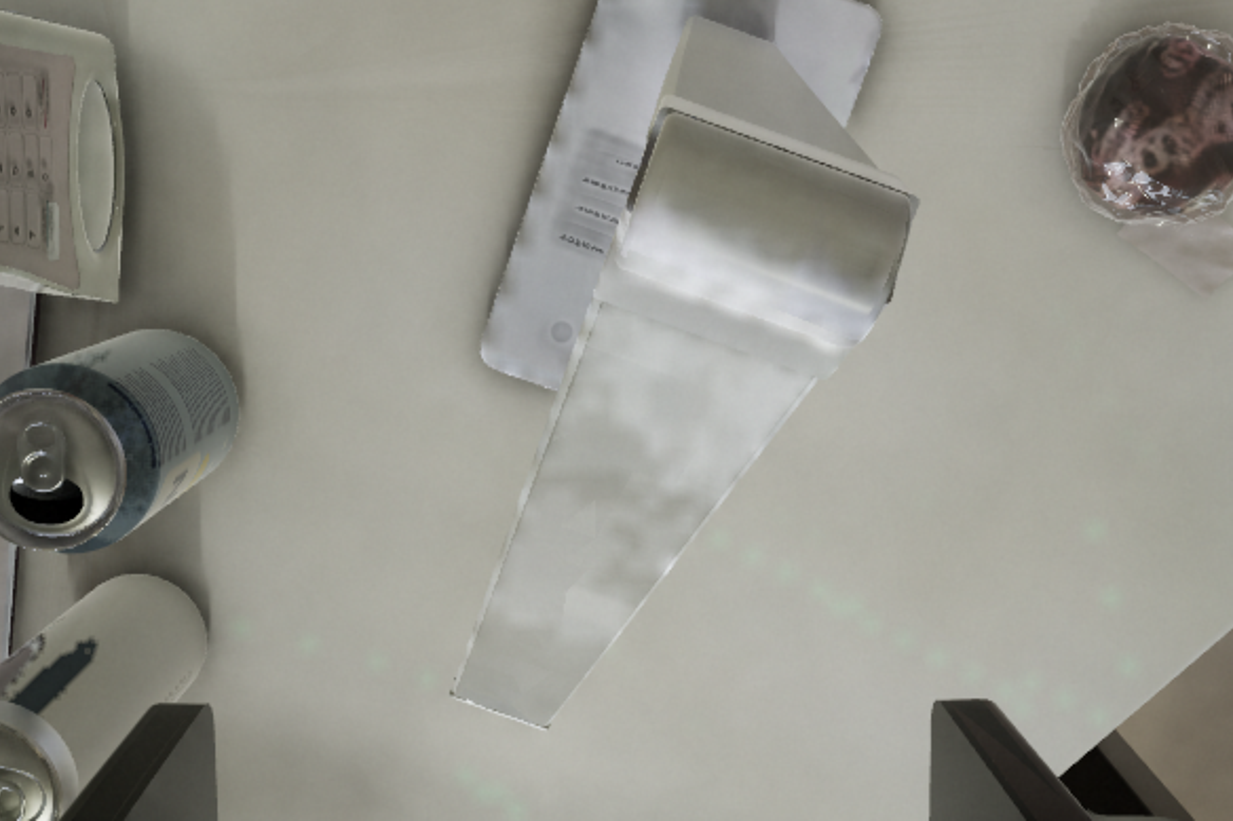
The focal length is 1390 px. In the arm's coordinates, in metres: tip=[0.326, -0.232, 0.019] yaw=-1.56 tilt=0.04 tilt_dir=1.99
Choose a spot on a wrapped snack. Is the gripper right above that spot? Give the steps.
Wrapped snack: at (1166, 89)
Spot straight below the gripper: (595, 533)
Error right in the image ≈ 0.199 m
Error up in the image ≈ 0.099 m
Image right, in the arm's axes = (cos(yaw), sin(yaw)) = (cos(-1.56), sin(-1.56)) = (0.011, -1.000)
Image up, in the arm's axes = (-sin(yaw), cos(yaw)) = (1.000, 0.011)
Move = error right × image right + error up × image up = 0.199 × (0.011, -1.000) + 0.099 × (1.000, 0.011) = (0.101, -0.198) m
Target = tip + move = (0.326, -0.232) + (0.101, -0.198) = (0.427, -0.430) m
Length of the move = √(0.101² + (-0.198)²) = 0.222 m
Lined up (within 0.02 m)? 0.222 ≥ 0.02, so no
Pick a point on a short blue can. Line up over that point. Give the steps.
Short blue can: at (34, 452)
Spot straight below the gripper: (595, 533)
Error right in the image ≈ -0.185 m
Error up in the image ≈ -0.022 m (measured parallel to the ground, though from here the point appears above the landing spot)
Image right, in the arm's axes = (cos(yaw), sin(yaw)) = (cos(-1.56), sin(-1.56)) = (0.011, -1.000)
Image up, in the arm's axes = (-sin(yaw), cos(yaw)) = (1.000, 0.011)
Move = error right × image right + error up × image up = -0.185 × (0.011, -1.000) + (-0.022) × (1.000, 0.011) = (-0.024, 0.185) m
Target = tip + move = (0.326, -0.232) + (-0.024, 0.185) = (0.302, -0.047) m
Length of the move = √((-0.024)² + 0.185²) = 0.187 m
Lined up to begin with (within 0.02 m)? 0.187 ≥ 0.02, so no
